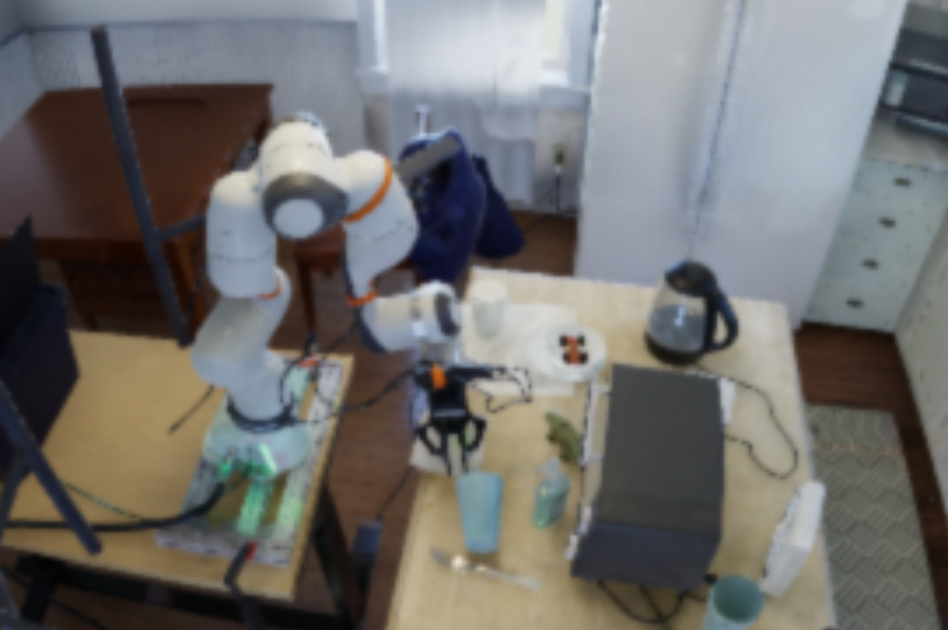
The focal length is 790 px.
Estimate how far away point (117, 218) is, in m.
2.229
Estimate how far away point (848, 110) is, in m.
2.407
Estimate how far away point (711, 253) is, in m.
2.868
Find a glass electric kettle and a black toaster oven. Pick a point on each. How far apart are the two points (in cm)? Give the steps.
Glass electric kettle: at (680, 320), depth ≈ 164.9 cm
Black toaster oven: at (652, 488), depth ≈ 125.2 cm
Offset across the image ≈ 30.0 cm
Depth offset = 164.9 - 125.2 = 39.7 cm
Straight-line distance = sqrt(offset across the image^2 + depth offset^2) = sqrt(30.0^2 + 39.7^2) = 49.8 cm
